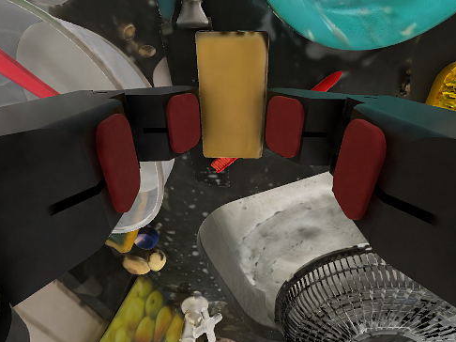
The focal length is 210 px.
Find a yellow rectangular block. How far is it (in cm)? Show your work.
Location: (236, 64)
Opposite edges: (232, 31), (232, 157)
Apparent size = 157 - 31 = 126 px
Real size ≈ 8.3 cm
Distance from the camera = focal length * real size / apparent size = 210 * 8.3 / 126 = 13.8 cm
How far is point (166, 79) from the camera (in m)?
0.233
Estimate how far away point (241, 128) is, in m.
0.158
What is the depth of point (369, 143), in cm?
6.8
